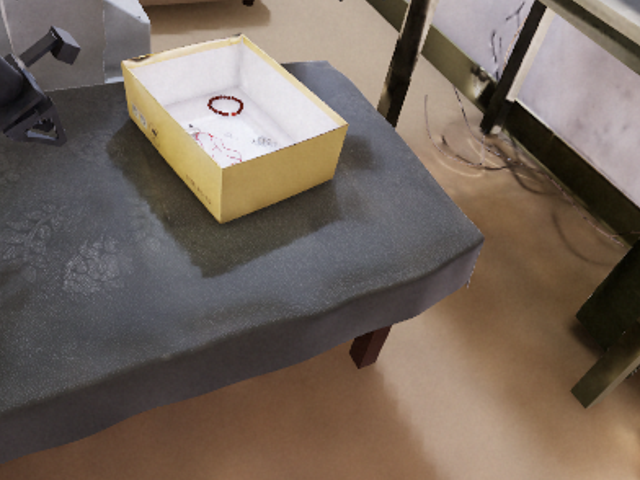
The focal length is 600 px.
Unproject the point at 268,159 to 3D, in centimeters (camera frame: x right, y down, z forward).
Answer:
(-7.7, -12.1, 89.8)

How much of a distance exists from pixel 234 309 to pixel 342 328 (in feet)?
0.581

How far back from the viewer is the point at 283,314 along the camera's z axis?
2.766ft

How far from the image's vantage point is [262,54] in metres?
1.090

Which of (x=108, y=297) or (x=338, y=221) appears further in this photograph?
(x=338, y=221)

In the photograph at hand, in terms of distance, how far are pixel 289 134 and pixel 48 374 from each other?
23.24 inches

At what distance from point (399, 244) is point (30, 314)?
0.544m

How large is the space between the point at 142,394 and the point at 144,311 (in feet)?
0.351

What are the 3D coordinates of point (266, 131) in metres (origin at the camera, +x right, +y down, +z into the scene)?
(-0.098, -0.201, 1.108)

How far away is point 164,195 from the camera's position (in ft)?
3.136

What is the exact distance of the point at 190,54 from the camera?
3.514ft

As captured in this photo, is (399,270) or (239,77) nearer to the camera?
(399,270)

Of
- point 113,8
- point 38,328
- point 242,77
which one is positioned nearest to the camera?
point 38,328

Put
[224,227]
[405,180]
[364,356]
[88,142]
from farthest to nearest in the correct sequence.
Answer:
[364,356] → [405,180] → [88,142] → [224,227]

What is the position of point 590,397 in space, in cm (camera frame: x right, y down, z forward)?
(59.3, 34.5, 133.3)

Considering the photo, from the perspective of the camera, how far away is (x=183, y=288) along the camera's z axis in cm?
83.8

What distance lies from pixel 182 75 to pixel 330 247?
0.438m

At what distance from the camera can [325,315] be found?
86.2 centimetres

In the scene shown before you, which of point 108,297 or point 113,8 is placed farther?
point 113,8

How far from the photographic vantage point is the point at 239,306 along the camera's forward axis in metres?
0.836

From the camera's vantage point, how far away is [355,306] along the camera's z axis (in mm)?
897

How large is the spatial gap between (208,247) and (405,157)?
43.6 cm

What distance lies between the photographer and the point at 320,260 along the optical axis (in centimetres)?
91.7
